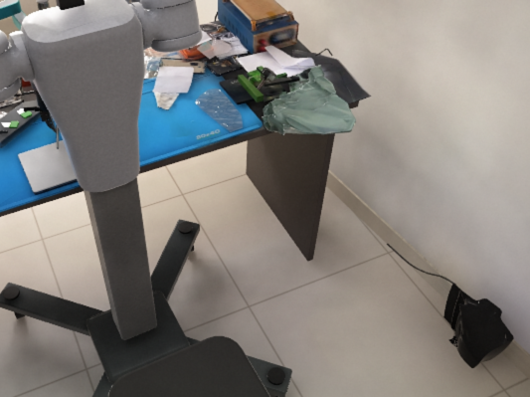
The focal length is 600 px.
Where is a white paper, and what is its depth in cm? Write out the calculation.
Pixel: (184, 79)
Edge pixels: (156, 79), (191, 79)
Size in pixels = 191 - 156 = 35 px
True size: about 11.1 cm
Depth = focal length * true size / size in pixels = 600 * 11.1 / 35 = 190.3 cm
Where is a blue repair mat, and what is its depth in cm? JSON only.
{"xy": [159, 132], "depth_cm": 172.0}
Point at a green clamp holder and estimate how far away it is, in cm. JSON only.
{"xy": [260, 78], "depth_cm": 185.5}
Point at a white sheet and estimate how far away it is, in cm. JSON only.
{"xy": [241, 49], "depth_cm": 199.0}
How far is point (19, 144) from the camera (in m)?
1.691
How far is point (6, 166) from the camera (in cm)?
163.0
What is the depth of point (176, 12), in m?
1.217
